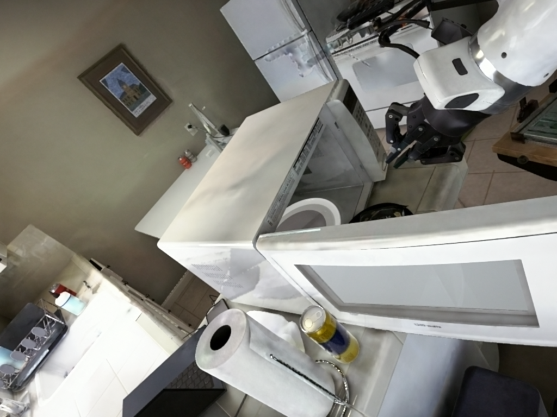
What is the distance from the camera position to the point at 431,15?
1.91 meters

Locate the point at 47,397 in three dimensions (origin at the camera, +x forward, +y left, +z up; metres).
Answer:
(1.254, 0.926, -0.756)

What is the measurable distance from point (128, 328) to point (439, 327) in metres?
1.12

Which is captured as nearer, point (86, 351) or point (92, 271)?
point (86, 351)

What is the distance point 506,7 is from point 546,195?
5.544ft

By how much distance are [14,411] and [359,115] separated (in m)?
1.63

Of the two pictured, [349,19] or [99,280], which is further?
[99,280]

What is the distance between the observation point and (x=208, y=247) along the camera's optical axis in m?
0.64

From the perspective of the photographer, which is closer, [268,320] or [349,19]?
[268,320]

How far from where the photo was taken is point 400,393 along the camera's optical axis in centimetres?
68.3

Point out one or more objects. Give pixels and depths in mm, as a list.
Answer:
- dish rack (42, 349): 1512 mm
- white microwave (296, 145): 693 mm
- paper towel stand (323, 389): 516 mm

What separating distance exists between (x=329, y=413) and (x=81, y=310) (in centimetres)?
147.1

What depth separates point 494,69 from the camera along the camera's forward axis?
31.4cm

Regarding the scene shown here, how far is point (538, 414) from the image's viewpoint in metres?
0.68

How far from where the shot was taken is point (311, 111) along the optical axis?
0.76 metres

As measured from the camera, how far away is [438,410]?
0.82m

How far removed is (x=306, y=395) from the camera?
534 millimetres

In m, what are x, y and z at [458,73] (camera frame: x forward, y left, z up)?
(0.326, -0.187, 0.141)
